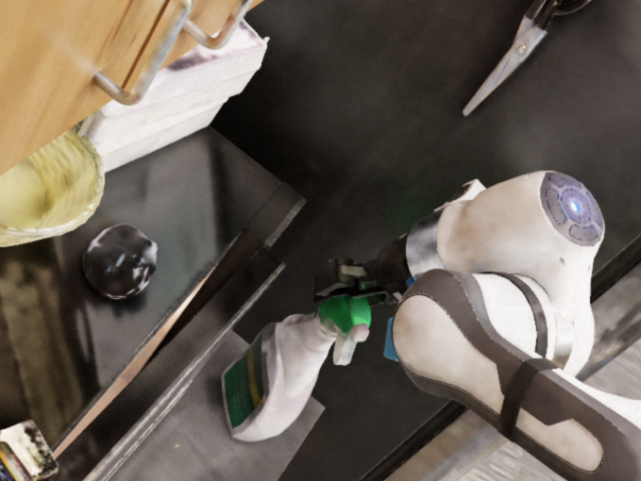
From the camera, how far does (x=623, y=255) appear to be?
39.97 inches

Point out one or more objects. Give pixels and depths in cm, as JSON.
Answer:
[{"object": "white spray bottle", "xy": [283, 390], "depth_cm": 112.9}, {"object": "scissors", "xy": [530, 38], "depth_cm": 92.1}]

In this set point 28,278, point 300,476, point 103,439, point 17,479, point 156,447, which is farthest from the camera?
point 300,476

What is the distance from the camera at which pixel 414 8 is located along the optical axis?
38.30 inches

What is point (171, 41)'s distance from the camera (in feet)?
1.944

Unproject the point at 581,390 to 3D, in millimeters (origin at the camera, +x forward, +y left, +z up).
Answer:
(687, -183, -105)

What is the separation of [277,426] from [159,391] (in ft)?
1.246

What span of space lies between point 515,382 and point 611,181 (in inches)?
13.35

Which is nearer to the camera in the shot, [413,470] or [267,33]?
[267,33]

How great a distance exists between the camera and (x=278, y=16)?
1047 millimetres

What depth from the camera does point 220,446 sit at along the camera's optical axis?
3.891 ft

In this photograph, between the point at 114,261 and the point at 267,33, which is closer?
the point at 114,261

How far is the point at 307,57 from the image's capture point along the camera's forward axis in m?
1.056

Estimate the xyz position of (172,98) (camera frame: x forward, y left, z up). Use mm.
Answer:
(881, 134, 128)

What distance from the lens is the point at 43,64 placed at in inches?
21.33

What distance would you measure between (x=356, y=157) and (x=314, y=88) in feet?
0.297

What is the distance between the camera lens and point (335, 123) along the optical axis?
1082mm

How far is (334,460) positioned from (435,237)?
0.564 metres
